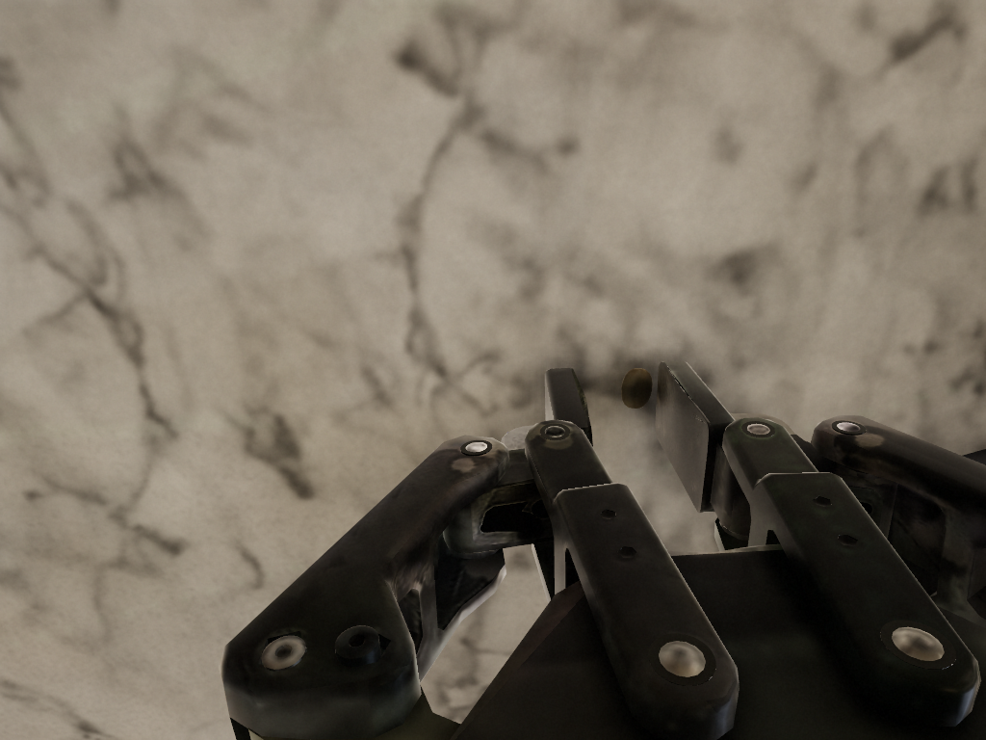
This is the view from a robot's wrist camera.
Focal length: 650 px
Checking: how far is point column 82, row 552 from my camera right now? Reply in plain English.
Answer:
Looks like 193 mm.
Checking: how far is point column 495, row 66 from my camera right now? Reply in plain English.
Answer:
Looks like 146 mm.
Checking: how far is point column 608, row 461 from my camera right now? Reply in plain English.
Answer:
Looks like 187 mm.
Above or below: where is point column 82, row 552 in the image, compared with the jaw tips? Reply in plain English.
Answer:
Point column 82, row 552 appears below the jaw tips in the image.
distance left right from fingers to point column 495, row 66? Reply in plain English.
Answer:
30 mm to the left, more or less.
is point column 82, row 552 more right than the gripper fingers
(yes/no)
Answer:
no
